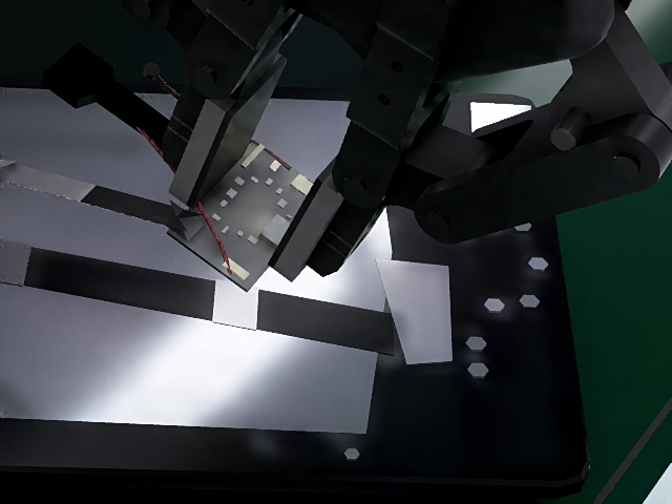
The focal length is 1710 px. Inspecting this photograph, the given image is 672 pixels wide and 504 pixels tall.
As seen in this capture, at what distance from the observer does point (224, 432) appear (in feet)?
1.302

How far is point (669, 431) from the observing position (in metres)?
0.417

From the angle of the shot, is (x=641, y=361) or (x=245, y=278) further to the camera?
(x=641, y=361)

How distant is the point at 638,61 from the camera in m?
0.303

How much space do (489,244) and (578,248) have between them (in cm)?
5.8

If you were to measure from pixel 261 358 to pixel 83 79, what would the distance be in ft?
0.265

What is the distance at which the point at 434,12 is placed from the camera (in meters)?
0.294

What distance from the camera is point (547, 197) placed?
12.54 inches

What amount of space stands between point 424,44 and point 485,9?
0.012 m

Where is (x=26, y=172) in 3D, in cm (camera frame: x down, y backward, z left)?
(-1.8, -39.8, 7.2)

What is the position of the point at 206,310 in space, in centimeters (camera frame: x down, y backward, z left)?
(1.5, -42.7, 3.2)

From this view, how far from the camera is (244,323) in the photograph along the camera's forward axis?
42.4 centimetres

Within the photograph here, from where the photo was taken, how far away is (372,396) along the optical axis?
407 mm

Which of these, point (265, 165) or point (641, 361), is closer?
point (265, 165)

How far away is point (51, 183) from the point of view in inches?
15.48

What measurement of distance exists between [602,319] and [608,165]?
177 millimetres

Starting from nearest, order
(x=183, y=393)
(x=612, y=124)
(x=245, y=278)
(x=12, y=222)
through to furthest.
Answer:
(x=612, y=124), (x=245, y=278), (x=183, y=393), (x=12, y=222)
